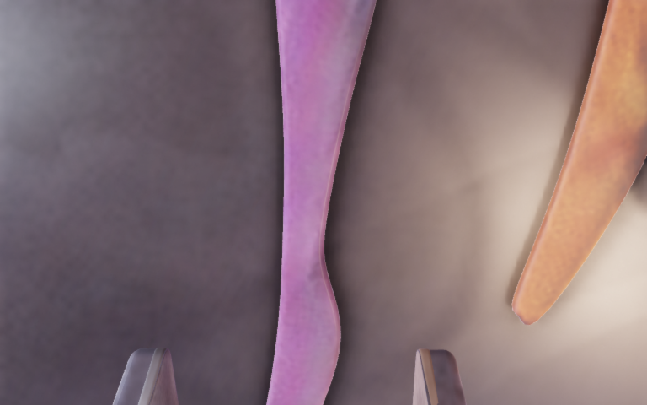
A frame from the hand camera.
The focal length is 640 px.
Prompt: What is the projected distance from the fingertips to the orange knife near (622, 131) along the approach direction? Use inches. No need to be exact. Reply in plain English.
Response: To be level with the orange knife near (622, 131), the gripper must still advance 3 in.

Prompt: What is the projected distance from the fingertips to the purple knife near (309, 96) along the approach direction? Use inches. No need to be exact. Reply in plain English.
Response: To be level with the purple knife near (309, 96), the gripper must still advance 3 in.

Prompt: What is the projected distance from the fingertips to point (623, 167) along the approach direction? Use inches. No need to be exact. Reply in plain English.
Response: To be level with point (623, 167), the gripper must still advance 3 in.

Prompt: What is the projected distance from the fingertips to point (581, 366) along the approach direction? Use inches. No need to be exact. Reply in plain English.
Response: To be level with point (581, 366), the gripper must still advance 3 in.

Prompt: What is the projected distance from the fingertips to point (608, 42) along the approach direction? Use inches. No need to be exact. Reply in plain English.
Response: To be level with point (608, 42), the gripper must still advance 3 in.

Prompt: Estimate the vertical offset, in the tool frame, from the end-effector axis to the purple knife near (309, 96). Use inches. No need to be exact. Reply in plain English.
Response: The TCP, moving up or down in the end effector's frame to center on the purple knife near (309, 96), needs to go 1 in up.

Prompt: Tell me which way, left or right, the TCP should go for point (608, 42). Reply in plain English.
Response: Point (608, 42) lies to the gripper's right.

